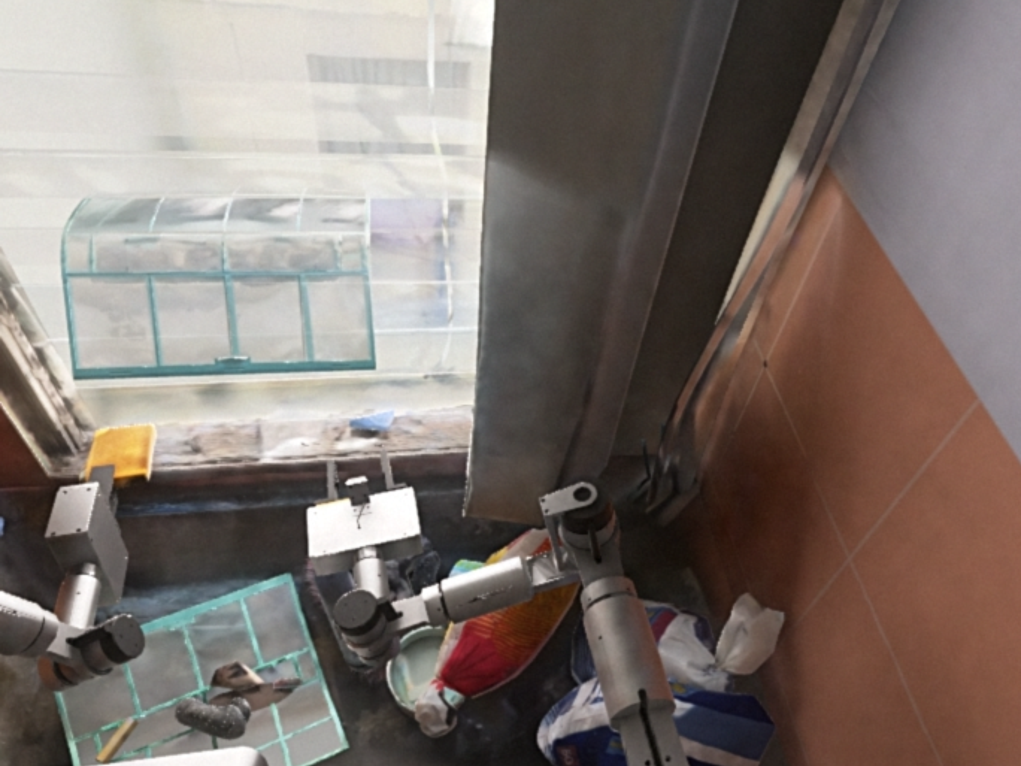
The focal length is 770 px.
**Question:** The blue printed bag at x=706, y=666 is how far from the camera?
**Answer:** Roughly 41.5 in

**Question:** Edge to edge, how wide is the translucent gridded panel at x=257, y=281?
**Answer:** Roughly 8.5 in

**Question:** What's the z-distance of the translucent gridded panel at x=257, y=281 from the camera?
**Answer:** Roughly 35.4 in

